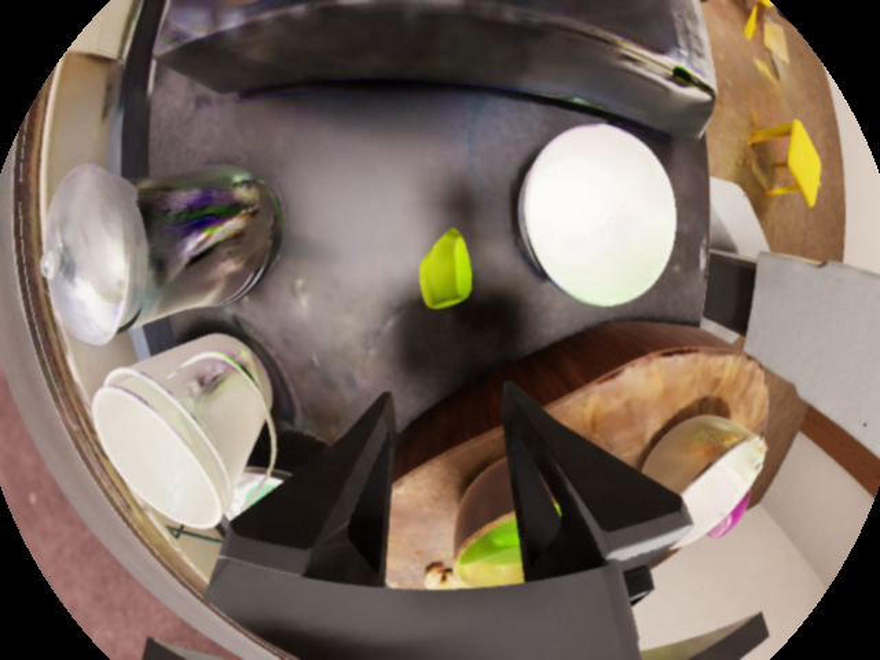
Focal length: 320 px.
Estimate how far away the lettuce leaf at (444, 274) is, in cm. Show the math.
Actual span: about 4.8 cm
Opposite edges: (438, 240), (451, 305)
Span in the image = sqrt((451 - 438)^2 + (305 - 240)^2) = 66 px
Distance from the camera = focal length * actual span / span in the image = 320 * 4.8 / 66 = 23.3 cm
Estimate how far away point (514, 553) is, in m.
0.17
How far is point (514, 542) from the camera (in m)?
0.16
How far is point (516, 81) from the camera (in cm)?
15.6
